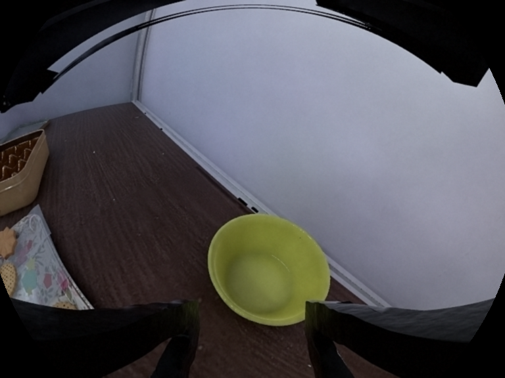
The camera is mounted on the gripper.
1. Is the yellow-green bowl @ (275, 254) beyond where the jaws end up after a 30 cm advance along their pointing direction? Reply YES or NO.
NO
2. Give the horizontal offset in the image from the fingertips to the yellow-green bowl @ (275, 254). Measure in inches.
1 in right
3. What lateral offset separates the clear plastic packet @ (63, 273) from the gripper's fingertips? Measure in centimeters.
18 cm left
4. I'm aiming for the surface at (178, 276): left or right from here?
Left
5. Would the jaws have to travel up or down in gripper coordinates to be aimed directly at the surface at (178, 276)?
Down
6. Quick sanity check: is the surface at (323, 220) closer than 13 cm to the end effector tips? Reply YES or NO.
NO
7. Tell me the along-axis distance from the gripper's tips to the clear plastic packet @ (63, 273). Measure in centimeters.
Around 3 cm
